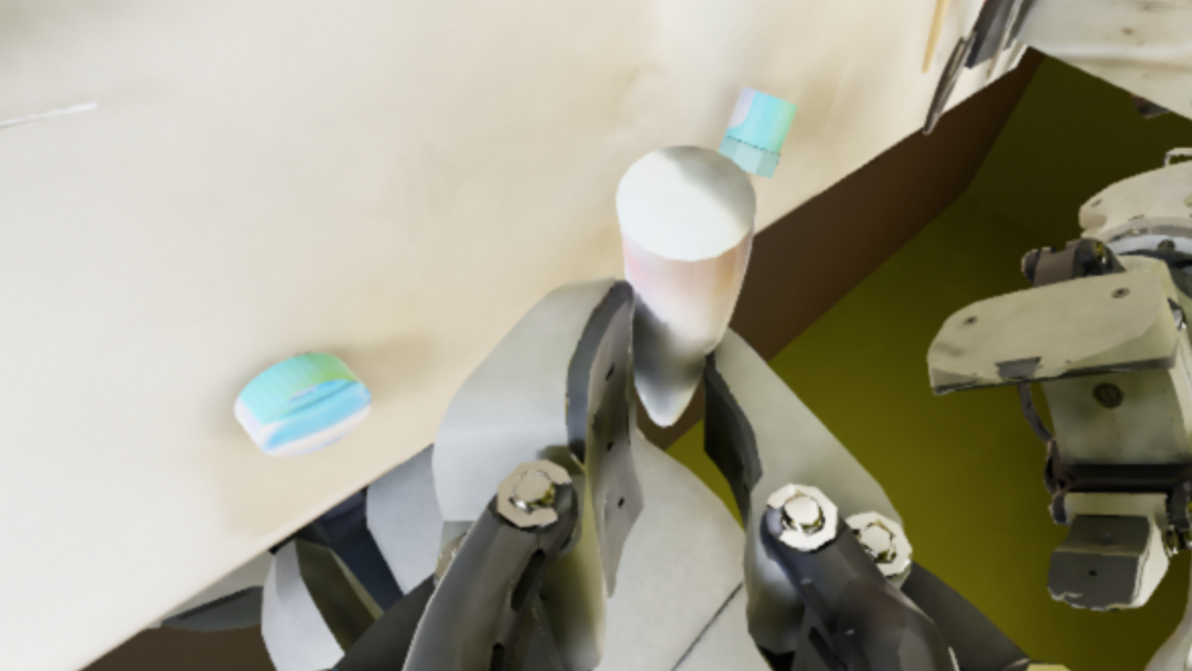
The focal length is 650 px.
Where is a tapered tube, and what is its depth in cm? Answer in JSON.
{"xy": [686, 236], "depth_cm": 8.1}
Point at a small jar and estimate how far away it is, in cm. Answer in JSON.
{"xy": [755, 132], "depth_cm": 27.6}
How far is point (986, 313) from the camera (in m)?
0.201
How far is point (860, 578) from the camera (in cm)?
7.3
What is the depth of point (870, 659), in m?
0.063
